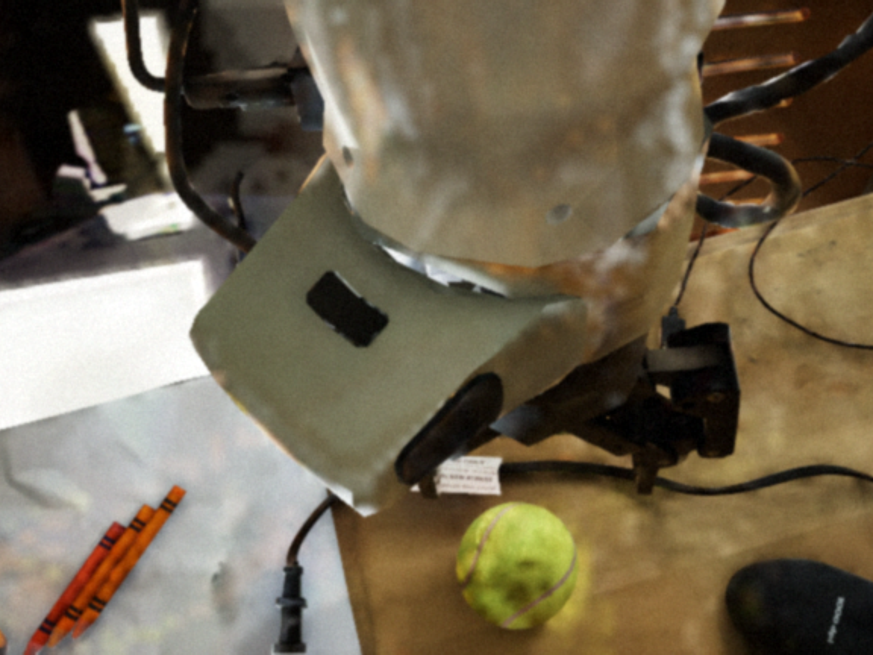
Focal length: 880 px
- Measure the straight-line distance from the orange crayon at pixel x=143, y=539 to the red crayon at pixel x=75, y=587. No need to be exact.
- My estimate is 4 cm.
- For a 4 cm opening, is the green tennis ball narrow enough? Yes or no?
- No
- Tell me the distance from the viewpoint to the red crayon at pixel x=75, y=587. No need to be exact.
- That's 47 cm.
